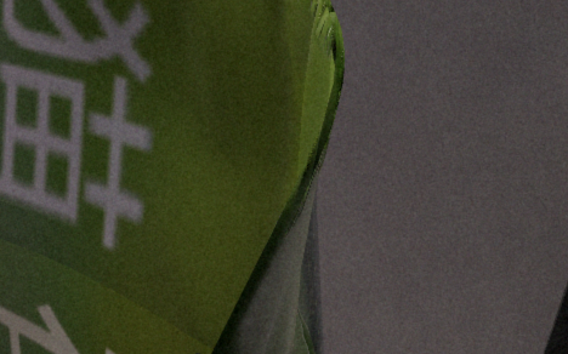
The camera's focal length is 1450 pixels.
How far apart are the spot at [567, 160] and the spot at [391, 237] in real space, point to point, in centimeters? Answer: Somewhere around 8.5 centimetres.
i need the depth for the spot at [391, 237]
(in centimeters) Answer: Roughly 56.4 centimetres from the viewpoint.
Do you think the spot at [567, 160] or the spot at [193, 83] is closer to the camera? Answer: the spot at [193, 83]
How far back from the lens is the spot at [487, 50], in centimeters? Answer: I'd say 51.8 centimetres.
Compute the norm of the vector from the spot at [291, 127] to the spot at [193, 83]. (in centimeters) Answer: Estimated: 2.1 centimetres.
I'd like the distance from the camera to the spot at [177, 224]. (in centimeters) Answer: It's about 18.0 centimetres away.
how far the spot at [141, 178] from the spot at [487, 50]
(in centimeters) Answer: About 34.7 centimetres.
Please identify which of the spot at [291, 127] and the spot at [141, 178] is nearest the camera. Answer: The spot at [291, 127].
